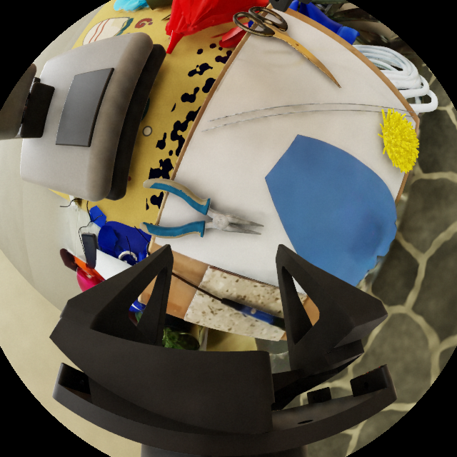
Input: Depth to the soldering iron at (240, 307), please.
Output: 9.5in
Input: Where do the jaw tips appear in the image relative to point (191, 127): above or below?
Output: below
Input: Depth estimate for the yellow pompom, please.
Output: 5.8in
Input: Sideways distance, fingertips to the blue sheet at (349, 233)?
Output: right 7.3in
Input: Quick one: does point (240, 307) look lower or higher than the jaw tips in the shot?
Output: lower
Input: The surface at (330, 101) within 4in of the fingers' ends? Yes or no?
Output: no
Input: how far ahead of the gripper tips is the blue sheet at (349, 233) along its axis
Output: 3.6in
